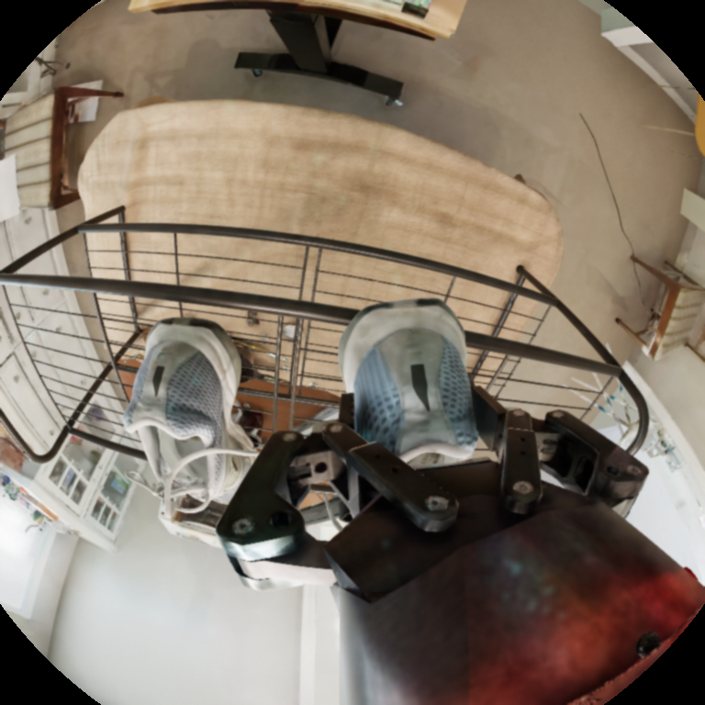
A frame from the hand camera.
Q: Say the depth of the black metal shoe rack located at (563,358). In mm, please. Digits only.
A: 250
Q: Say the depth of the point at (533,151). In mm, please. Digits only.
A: 928
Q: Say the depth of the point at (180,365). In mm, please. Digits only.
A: 177
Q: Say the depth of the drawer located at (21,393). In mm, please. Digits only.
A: 878
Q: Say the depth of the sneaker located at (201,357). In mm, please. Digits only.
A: 196
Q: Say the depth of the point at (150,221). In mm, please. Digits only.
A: 438
